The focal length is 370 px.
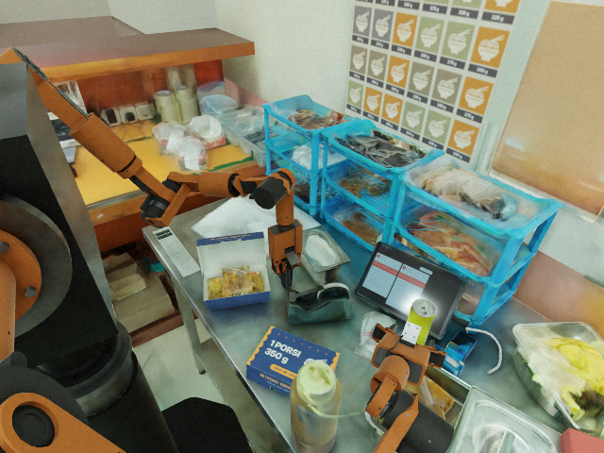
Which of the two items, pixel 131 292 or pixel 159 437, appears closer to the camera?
pixel 159 437

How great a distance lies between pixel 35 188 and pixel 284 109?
1.08 m

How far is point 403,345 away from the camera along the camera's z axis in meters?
0.64

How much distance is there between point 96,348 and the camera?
59.5cm

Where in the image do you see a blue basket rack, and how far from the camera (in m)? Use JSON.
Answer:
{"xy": [273, 109], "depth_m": 1.302}

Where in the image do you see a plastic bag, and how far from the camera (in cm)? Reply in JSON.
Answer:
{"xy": [192, 152], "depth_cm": 154.2}

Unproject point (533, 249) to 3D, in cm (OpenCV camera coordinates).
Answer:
(55.2, 5.5, 88.1)

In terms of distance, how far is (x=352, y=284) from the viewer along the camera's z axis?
104.8cm

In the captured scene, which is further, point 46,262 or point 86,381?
point 86,381

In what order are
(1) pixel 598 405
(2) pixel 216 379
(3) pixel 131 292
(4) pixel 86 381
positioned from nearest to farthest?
(4) pixel 86 381 → (1) pixel 598 405 → (2) pixel 216 379 → (3) pixel 131 292

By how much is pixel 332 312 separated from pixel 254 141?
3.177ft

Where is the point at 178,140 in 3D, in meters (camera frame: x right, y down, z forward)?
(-0.535, -0.375, 1.607)

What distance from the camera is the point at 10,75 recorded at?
444 millimetres

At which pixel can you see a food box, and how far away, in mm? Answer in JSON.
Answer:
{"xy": [250, 248], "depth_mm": 1006}

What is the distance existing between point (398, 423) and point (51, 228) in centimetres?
42.5

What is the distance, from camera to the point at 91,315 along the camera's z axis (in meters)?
0.43

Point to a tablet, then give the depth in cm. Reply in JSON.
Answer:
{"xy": [386, 283], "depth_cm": 97.4}

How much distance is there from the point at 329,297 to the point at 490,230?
1.281 ft

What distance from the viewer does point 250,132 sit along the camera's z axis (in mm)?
1692

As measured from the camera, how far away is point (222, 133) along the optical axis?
1735 mm

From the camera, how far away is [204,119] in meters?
1.73
